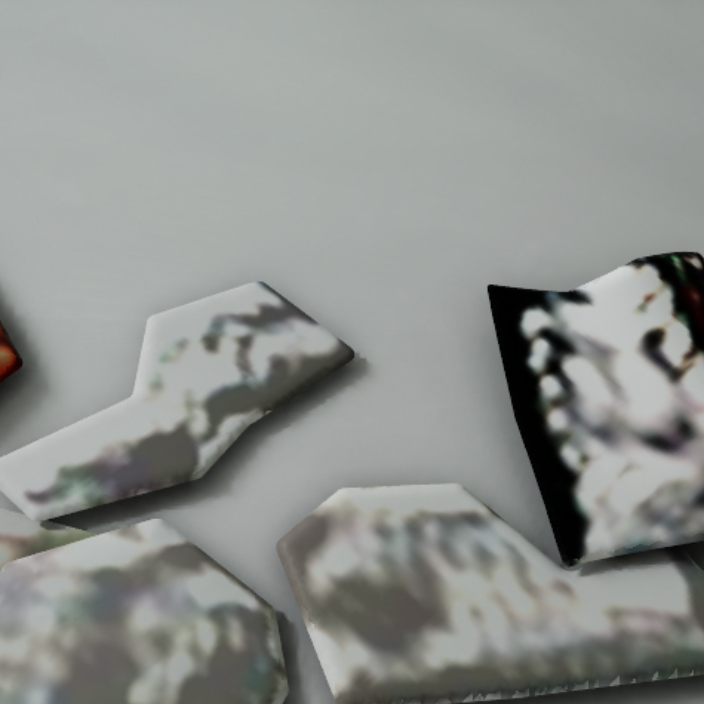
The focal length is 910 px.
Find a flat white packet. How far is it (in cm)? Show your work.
Position in the image: (384, 615)
Edge pixels: (298, 604), (700, 570)
Span in pixels = √((700 − 298)² + (604 − 570)²) = 403 px
True span ≈ 12.5 cm
Distance = focal length × true span ÷ span in pixels = 910 × 12.5 ÷ 403 = 28.2 cm
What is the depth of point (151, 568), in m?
0.281
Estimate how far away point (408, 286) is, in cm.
35.8
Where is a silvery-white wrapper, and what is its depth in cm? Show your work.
Position in the image: (159, 445)
Edge pixels: (25, 513), (294, 305)
Span in pixels = √((294 − 25)² + (513 − 305)²) = 340 px
True span ≈ 12.3 cm
Distance = focal length × true span ÷ span in pixels = 910 × 12.3 ÷ 340 = 32.9 cm
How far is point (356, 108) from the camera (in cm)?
42.3
